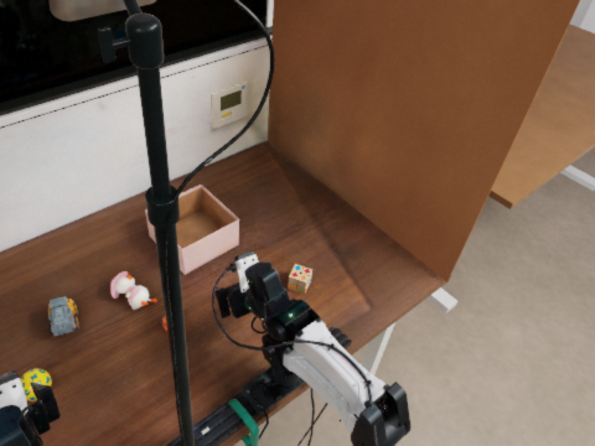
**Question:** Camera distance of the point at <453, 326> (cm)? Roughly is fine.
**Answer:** 220

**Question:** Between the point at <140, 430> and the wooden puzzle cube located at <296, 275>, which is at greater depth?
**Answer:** wooden puzzle cube located at <296, 275>

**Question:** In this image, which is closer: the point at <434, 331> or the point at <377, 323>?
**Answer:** point at <377, 323>

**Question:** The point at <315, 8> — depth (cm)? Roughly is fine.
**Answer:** 134

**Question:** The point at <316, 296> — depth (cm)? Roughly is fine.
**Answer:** 132

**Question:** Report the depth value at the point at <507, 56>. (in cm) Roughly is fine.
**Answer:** 100

